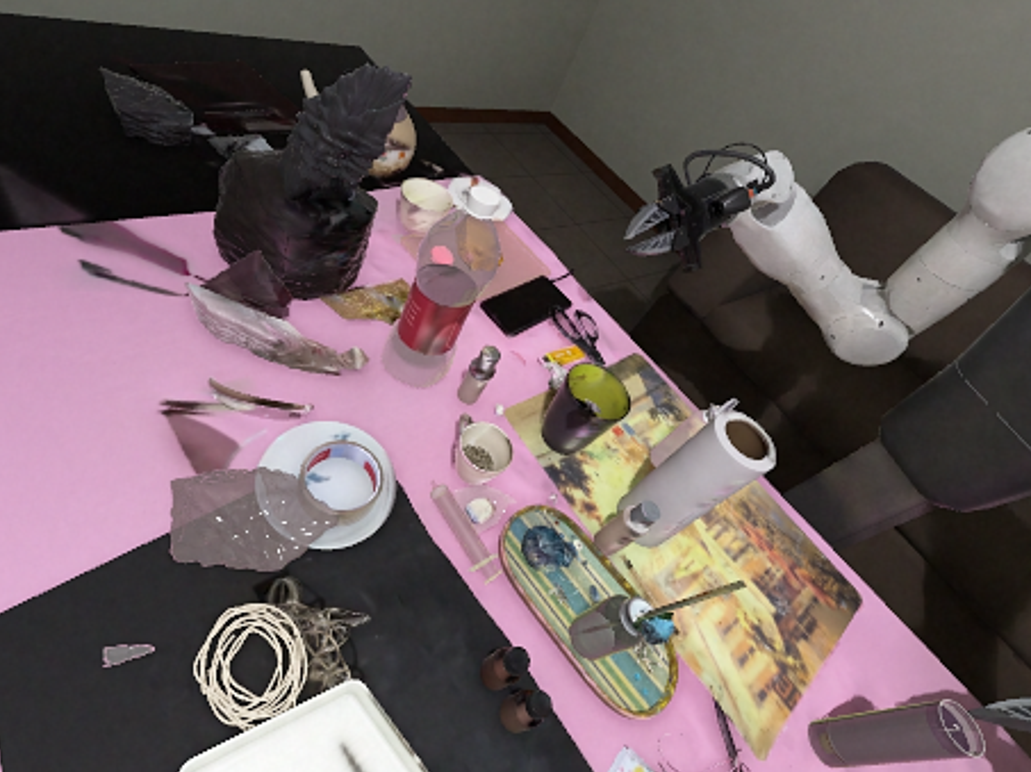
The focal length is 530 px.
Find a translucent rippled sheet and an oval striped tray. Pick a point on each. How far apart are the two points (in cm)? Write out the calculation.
Translucent rippled sheet: pixel (217, 518), depth ~ 48.1 cm
Oval striped tray: pixel (531, 584), depth ~ 56.8 cm
Gap across the image ~ 31.4 cm
Depth gap = 56.8 - 48.1 = 8.7 cm
Distance = sqrt(gap across the image**2 + depth gap**2) = sqrt(31.4**2 + 8.7**2) = 32.6 cm
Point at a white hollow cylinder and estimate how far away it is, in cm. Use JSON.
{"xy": [736, 461], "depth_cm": 51.3}
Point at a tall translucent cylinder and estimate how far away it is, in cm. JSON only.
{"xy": [838, 743], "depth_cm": 53.6}
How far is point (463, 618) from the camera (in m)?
0.528
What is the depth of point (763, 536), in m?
0.727
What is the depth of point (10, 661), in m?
0.401
